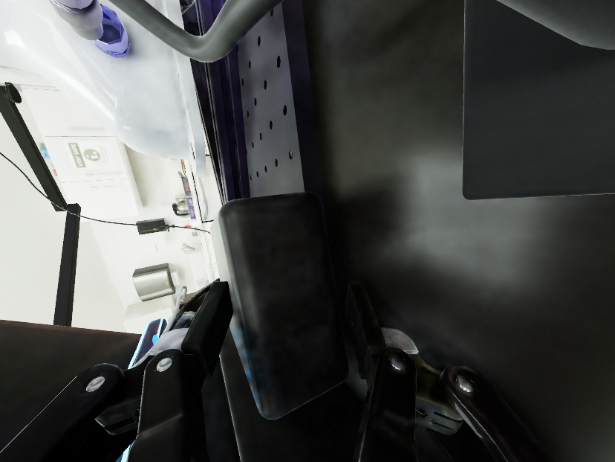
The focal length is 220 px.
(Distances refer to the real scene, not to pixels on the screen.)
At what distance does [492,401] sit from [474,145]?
0.225ft

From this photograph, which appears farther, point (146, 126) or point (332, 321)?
point (146, 126)

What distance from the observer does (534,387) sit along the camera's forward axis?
0.061 metres

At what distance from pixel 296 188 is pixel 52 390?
301 mm

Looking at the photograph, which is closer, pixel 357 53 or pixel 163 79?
pixel 357 53

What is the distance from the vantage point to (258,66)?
15.8 centimetres

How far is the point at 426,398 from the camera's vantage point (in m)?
0.066

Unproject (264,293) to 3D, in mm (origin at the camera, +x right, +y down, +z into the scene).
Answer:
(-19, 27, 91)

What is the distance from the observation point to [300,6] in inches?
4.84

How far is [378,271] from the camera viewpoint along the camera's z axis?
0.107 meters

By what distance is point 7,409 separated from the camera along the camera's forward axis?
6.47 inches

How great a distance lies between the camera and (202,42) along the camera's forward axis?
0.115 m

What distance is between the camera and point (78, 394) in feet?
0.192

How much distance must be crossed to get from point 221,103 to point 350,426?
0.257 meters

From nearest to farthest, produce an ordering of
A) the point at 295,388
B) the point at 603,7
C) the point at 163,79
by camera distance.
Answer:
the point at 603,7
the point at 295,388
the point at 163,79

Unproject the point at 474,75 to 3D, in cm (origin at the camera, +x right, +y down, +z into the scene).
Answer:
(3.5, -3.3, 5.0)

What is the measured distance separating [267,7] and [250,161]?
0.144 metres
